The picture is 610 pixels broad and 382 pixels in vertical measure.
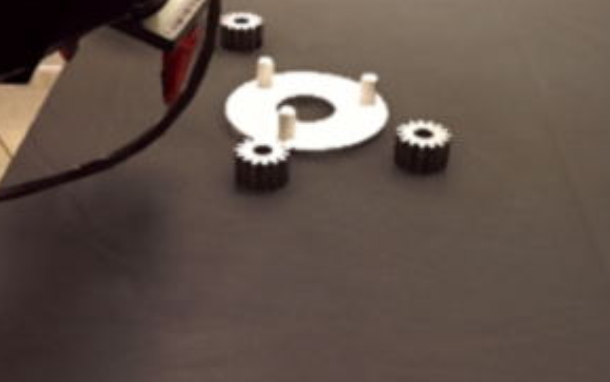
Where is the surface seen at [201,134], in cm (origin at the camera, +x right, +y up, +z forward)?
(-8.7, 4.8, 79.4)

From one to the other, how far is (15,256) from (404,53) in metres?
0.456

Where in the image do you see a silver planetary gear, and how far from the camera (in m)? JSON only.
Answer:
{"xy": [433, 148], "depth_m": 0.742}

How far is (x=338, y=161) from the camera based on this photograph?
2.515ft

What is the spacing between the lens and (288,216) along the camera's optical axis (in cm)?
69.9

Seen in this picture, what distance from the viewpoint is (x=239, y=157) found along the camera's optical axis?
718 millimetres

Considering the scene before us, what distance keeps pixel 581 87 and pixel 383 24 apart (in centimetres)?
21.3

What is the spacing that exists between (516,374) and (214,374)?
176 millimetres

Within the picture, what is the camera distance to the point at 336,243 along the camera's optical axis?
26.51 inches

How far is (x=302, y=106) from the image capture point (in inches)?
33.13

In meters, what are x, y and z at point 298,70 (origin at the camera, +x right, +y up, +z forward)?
(-0.007, 0.113, 0.901)

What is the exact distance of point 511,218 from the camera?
0.710 metres

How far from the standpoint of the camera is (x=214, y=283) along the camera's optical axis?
0.628 meters

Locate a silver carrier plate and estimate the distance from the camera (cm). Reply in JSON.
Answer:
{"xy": [273, 91], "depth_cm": 84.6}

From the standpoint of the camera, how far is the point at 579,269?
2.177ft

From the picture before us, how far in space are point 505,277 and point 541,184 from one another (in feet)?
0.414
